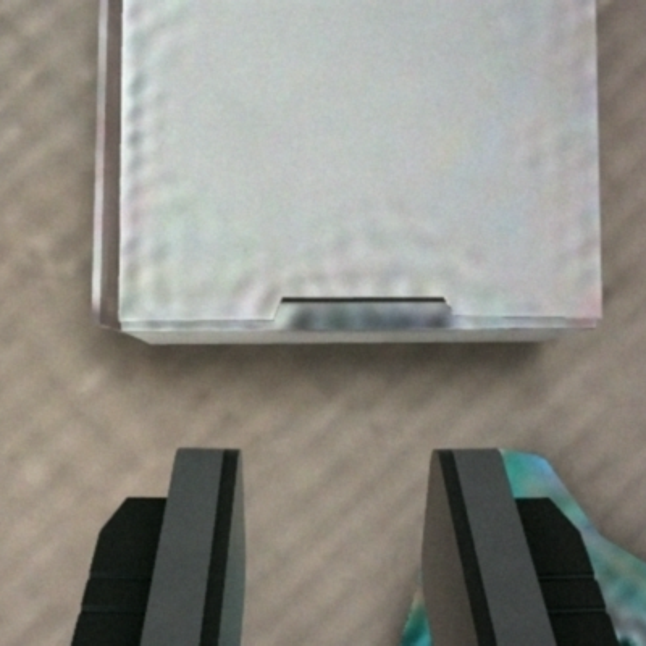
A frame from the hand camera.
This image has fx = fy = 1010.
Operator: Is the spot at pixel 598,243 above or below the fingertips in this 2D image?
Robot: above
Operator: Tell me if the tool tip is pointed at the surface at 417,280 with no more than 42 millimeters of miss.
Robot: yes
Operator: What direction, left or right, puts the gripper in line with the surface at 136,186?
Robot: left
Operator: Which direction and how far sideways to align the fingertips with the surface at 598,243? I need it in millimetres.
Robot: right 54
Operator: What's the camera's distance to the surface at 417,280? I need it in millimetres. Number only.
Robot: 193
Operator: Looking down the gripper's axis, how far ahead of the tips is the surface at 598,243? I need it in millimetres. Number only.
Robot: 93
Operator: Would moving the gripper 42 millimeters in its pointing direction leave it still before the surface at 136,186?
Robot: yes
